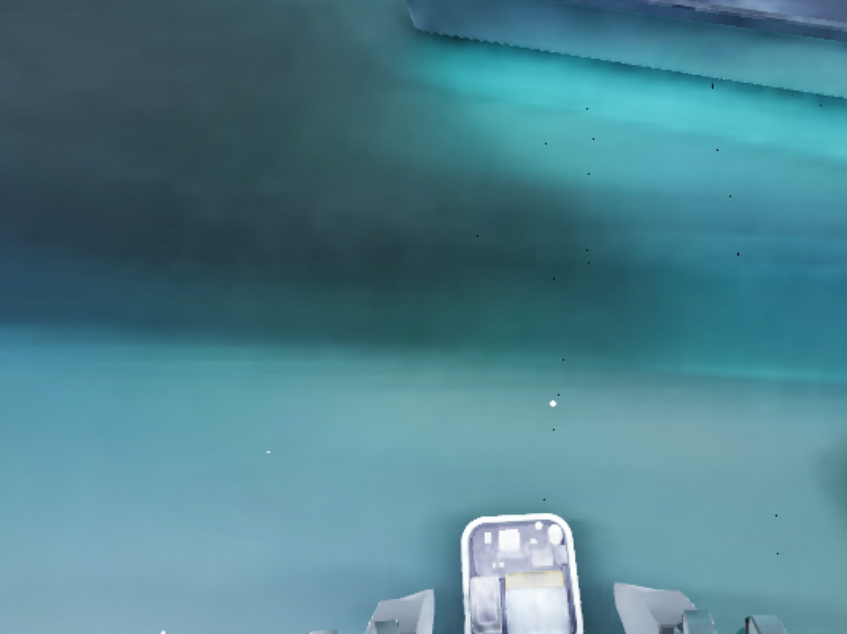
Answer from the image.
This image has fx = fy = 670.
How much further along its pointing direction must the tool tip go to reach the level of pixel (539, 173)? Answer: Around 3.8 inches
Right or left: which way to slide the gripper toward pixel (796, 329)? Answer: Right
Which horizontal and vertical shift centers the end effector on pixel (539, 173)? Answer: Right by 0.6 inches, up by 6.8 inches
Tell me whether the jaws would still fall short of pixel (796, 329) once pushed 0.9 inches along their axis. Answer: Yes
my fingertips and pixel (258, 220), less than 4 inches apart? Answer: No
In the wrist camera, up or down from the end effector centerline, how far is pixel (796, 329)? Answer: Up by 3.6 inches
